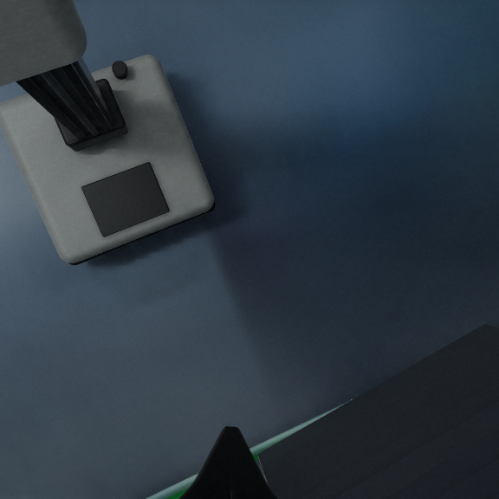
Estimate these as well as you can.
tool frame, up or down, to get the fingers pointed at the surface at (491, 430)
To aim directly at the surface at (491, 430), the end effector must shift, in its own frame, down.
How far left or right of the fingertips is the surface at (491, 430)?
I need to move sideways to line up with the surface at (491, 430), and the move is 27.2 cm to the right.
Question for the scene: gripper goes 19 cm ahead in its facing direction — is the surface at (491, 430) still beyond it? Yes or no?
yes
